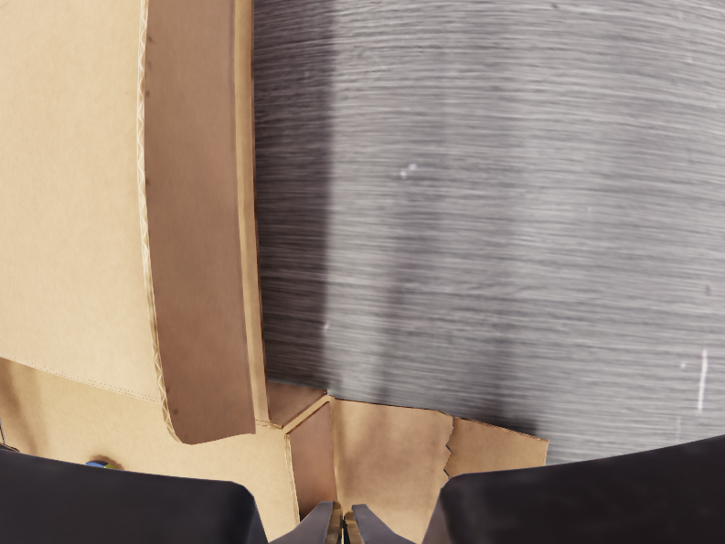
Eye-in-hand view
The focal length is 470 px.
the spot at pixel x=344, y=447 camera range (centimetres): 13.1
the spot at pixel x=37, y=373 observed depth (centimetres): 17.3
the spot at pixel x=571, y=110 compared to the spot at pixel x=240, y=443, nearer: spot at pixel x=571, y=110
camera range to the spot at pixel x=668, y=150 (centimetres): 9.8
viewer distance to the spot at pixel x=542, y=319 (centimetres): 11.2
